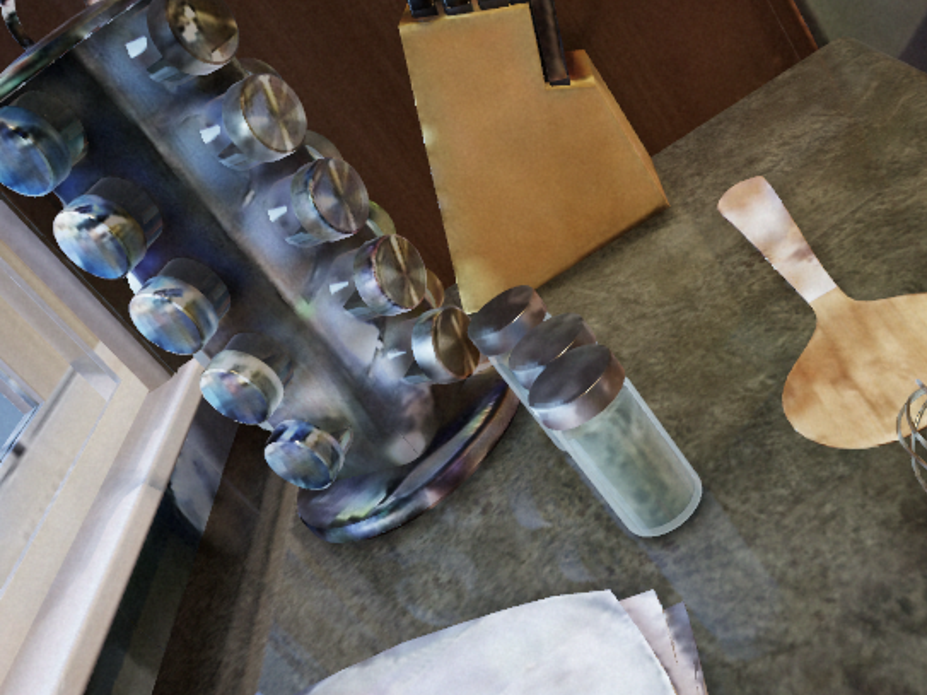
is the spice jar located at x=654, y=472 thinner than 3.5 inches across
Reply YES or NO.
YES
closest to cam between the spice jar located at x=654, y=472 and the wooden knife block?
the spice jar
